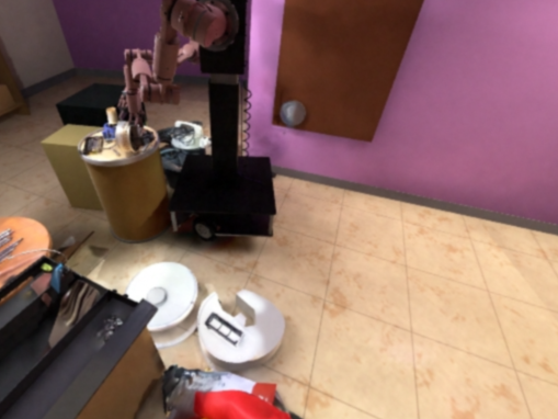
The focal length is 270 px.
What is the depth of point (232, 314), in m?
1.31
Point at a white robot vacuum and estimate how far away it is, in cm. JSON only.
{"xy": [264, 335], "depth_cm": 114.7}
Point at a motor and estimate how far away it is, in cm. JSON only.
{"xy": [138, 140], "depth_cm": 127.5}
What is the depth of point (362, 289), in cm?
143.5
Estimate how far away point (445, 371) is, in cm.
114.2
